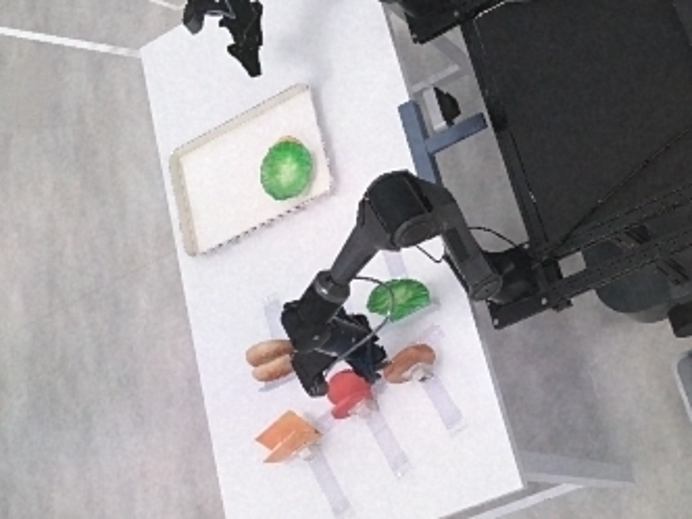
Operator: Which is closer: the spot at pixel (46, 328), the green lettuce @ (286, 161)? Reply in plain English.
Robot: Between the spot at pixel (46, 328) and the green lettuce @ (286, 161), the lens is nearest to the green lettuce @ (286, 161).
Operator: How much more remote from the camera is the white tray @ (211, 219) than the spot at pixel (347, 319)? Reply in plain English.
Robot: Depth-wise, the white tray @ (211, 219) exceeds the spot at pixel (347, 319) by 49 centimetres.
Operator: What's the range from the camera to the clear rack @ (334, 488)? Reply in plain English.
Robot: Seen from the camera, the clear rack @ (334, 488) lies at a depth of 196 centimetres.
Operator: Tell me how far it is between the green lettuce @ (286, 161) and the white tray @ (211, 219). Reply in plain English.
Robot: Taking depth into account, the green lettuce @ (286, 161) and the white tray @ (211, 219) are 21 centimetres apart.
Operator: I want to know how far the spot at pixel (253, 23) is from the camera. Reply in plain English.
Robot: The camera depth at the spot at pixel (253, 23) is 201 centimetres.
